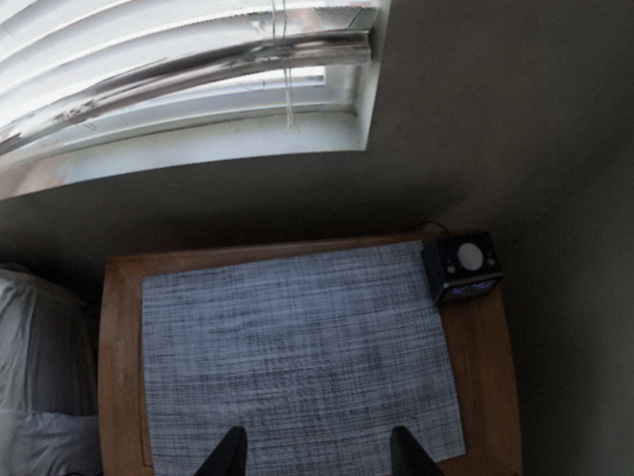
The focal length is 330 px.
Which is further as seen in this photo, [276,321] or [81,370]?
[81,370]

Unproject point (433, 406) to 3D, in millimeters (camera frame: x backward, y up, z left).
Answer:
(-394, -231, -161)

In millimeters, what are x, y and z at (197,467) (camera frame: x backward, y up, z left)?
(-356, -316, 166)

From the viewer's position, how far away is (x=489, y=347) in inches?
16.73

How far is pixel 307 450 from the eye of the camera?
1.224 feet

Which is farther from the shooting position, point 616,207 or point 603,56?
point 616,207

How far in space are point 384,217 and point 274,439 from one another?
42.9 centimetres

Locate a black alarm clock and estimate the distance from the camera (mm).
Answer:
(459,266), 410 mm

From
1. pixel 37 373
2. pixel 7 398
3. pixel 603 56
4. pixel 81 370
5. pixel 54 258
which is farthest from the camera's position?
pixel 54 258

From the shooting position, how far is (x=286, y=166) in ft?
1.474

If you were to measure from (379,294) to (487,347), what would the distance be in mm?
186

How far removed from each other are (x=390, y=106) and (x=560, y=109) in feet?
0.813

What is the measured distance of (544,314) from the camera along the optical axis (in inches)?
25.44

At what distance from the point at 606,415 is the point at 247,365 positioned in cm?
68.0

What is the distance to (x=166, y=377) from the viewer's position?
16.15 inches

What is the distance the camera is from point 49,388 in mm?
475

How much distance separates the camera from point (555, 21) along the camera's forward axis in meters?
0.221

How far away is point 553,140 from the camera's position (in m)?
0.400
